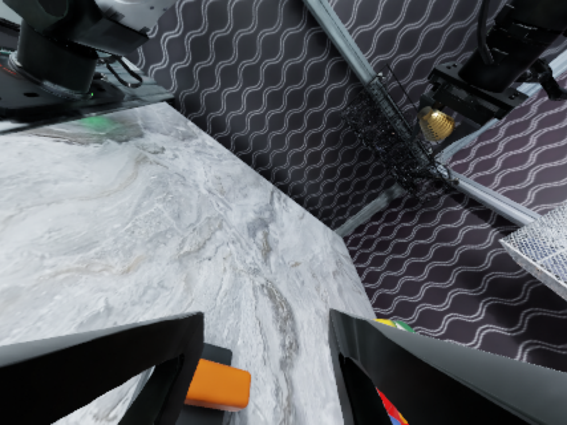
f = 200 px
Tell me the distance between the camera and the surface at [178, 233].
roughly 26.3 cm
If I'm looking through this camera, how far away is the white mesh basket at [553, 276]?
roughly 27.3 cm
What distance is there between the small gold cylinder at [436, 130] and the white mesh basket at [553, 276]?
roughly 26.4 cm
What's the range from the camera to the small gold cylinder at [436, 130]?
roughly 26.7 cm
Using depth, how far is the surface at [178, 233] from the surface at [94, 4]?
roughly 24.6 cm
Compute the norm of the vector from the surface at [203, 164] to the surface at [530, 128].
roughly 84.6 cm
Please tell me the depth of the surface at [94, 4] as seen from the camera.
roughly 19.6 cm
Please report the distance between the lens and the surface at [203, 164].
roughly 42.0 cm
